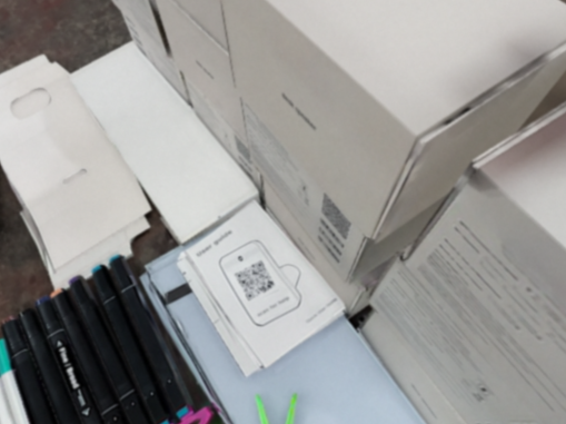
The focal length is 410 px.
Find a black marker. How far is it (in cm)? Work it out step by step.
Pixel: (97, 334)
Opposite edges: (75, 276), (127, 391)
Size in pixels = √((127 - 75)² + (391 - 276)²) = 126 px
True size ≈ 11.4 cm
Depth = focal length · true size / size in pixels = 410 · 11.4 / 126 = 37.1 cm
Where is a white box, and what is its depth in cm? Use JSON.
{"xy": [384, 102], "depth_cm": 13.2}
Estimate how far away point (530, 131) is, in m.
0.126
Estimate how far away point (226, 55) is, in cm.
26.9
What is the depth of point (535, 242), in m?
0.114
